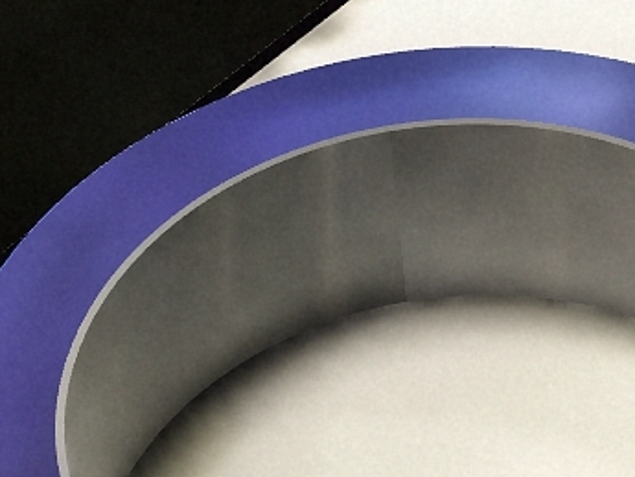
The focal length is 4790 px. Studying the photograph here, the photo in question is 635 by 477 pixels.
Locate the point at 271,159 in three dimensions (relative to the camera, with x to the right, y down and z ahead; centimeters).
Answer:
(-0.5, -0.8, 50.8)

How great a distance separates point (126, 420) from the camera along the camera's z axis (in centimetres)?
50.8

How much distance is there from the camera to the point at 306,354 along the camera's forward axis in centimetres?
52.4

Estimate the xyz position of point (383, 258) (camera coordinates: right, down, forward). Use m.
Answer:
(0.007, 0.002, 0.522)

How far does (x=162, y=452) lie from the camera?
1.692 ft

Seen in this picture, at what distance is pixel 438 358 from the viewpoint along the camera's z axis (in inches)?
20.55

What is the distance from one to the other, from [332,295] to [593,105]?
0.037 m

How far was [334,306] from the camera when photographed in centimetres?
52.5

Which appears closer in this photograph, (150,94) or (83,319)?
(83,319)

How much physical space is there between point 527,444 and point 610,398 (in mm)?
11

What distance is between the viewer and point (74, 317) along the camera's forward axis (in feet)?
1.619

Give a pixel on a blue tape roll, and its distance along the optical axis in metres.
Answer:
(600,161), 0.508 metres

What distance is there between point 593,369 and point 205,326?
0.042m

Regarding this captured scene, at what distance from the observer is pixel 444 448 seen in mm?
512

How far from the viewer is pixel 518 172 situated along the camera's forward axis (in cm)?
51.3

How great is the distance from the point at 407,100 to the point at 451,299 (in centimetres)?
2.7
